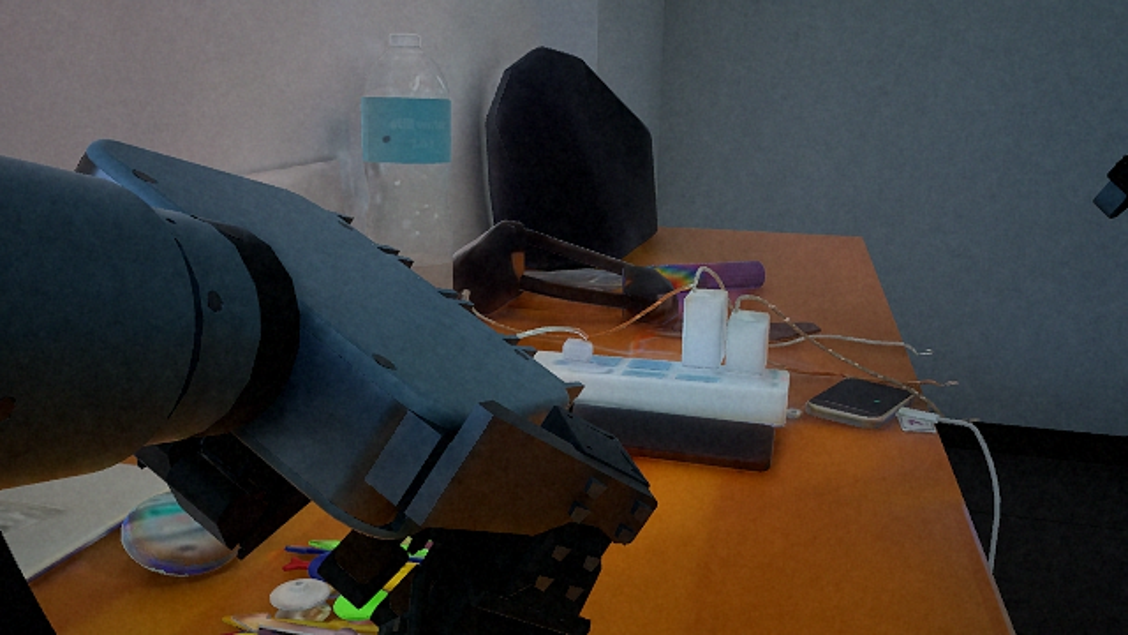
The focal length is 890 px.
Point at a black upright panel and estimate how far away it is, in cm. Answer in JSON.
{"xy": [600, 168], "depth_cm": 144.4}
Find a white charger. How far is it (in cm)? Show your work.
Location: (741, 358)
Edges: (745, 373), (749, 310)
Apparent span = √((749 − 745)² + (373 − 310)²) = 63 px
Physical span ≈ 5.2 cm
Depth = focal length × physical span / apparent span = 890 × 5.2 / 63 = 73.5 cm
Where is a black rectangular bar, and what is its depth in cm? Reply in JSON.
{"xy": [751, 441], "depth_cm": 60.4}
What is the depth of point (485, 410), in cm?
15.9
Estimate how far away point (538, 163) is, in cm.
133.6
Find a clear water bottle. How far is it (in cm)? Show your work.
Location: (399, 147)
Edges: (363, 168), (451, 167)
Apparent span = √((451 − 363)² + (168 − 167)²) = 88 px
Physical span ≈ 9.1 cm
Depth = focal length × physical span / apparent span = 890 × 9.1 / 88 = 92.0 cm
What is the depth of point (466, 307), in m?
0.28
